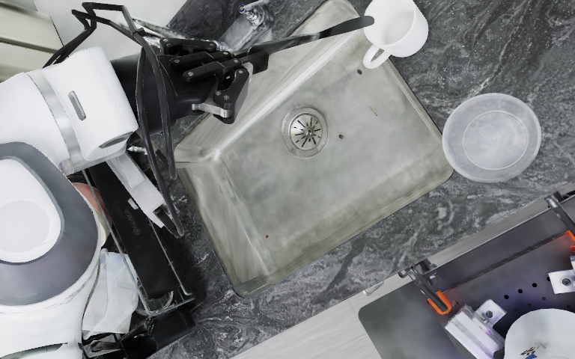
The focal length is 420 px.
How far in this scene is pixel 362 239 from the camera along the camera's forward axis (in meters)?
0.73

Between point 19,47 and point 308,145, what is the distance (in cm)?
58.3

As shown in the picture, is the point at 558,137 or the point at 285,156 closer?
the point at 558,137

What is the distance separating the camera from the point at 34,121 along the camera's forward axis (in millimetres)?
306

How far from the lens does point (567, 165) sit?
0.57m

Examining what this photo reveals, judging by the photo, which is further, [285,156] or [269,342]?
[269,342]

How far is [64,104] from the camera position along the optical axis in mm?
315

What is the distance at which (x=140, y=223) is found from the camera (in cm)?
89.6

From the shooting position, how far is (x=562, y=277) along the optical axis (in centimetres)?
66.6

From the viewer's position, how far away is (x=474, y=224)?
0.64 m

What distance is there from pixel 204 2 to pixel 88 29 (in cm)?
47.0

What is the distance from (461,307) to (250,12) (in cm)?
66.4

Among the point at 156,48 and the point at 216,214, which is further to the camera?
the point at 216,214

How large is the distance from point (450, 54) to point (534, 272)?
1.259ft

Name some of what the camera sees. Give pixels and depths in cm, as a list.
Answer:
- sink drain strainer (311,134): 96.7 cm
- utensil (348,25): 54.3 cm
- white mug (392,34): 68.2 cm
- clear plastic tub (478,134): 62.5 cm

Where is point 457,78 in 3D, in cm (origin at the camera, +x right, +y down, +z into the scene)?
(26.0, -15.4, 63.9)

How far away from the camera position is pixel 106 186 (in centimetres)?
88.5

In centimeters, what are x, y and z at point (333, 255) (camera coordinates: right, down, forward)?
(8.4, 13.8, 76.1)
